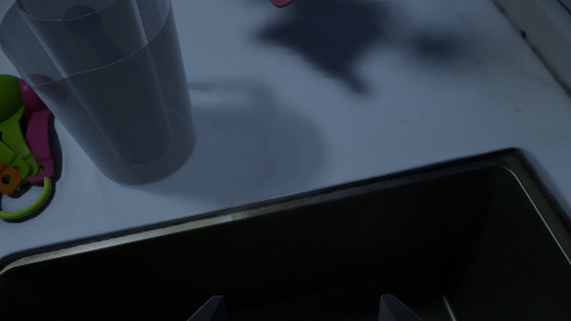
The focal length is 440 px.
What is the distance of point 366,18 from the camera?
421 millimetres

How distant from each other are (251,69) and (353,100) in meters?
0.10

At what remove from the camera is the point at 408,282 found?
49.1cm

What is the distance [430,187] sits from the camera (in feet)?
1.10

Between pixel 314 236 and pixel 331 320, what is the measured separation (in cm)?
15.6

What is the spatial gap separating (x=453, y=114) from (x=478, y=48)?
0.09m

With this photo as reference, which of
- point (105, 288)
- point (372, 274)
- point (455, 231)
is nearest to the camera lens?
point (105, 288)

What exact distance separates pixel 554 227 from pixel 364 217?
0.431 ft

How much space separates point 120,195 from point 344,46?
23.2 cm

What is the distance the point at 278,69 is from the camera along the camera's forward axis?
0.39 m

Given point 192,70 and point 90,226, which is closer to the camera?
point 90,226

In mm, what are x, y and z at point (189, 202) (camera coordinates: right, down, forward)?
(-69, 30, 310)

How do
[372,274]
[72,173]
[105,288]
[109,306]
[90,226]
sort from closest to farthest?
[90,226], [72,173], [105,288], [109,306], [372,274]

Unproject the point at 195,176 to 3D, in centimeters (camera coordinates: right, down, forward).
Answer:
(-6.7, 1.2, 32.3)

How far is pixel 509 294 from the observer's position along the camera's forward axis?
36.2 cm

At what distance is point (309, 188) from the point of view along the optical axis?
315 millimetres

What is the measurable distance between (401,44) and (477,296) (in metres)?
0.25

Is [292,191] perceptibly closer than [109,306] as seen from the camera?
Yes

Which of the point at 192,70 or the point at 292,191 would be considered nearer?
the point at 292,191

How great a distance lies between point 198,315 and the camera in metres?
0.10

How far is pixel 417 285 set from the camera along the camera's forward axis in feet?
1.60

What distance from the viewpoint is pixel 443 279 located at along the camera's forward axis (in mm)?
481

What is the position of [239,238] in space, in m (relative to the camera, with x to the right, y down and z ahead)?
(-0.035, 0.059, 0.332)
